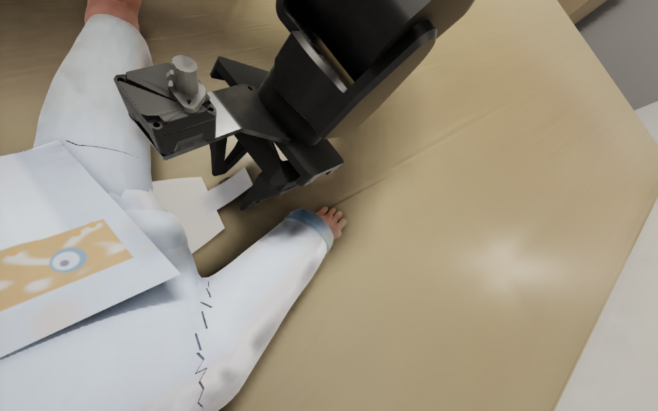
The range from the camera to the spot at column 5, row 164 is 12.3 centimetres.
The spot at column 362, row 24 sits 11.0 centimetres from the camera.
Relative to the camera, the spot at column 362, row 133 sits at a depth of 31.1 centimetres.
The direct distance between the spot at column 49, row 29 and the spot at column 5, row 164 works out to 20.2 centimetres.
